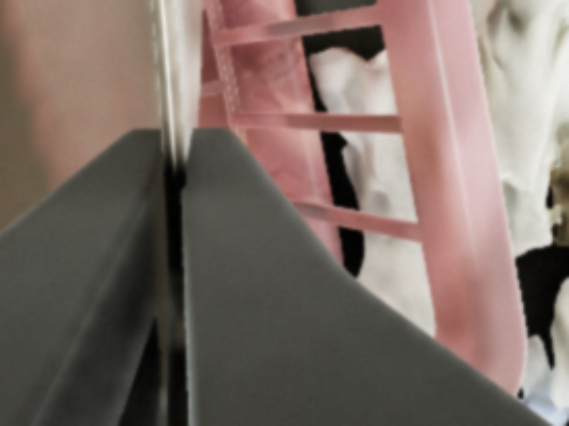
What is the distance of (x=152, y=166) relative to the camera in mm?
68

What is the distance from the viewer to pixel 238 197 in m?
0.06

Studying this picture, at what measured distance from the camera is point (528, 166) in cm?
31.0

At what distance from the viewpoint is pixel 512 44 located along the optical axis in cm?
31.2

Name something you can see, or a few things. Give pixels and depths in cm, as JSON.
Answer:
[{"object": "pink plastic dish rack", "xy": [445, 232], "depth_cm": 23.4}]

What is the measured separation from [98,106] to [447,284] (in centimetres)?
10.1

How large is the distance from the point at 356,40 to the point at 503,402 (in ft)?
1.02

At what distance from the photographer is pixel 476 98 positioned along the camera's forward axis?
8.90 inches

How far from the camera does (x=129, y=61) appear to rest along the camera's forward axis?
0.475ft

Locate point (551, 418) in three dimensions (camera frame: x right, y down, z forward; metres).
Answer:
(0.086, 0.066, 0.363)

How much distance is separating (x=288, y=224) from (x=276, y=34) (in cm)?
22.6

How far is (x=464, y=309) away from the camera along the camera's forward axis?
0.772 ft

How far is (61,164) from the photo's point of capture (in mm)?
201

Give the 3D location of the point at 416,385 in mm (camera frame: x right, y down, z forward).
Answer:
(4, 6, 38)
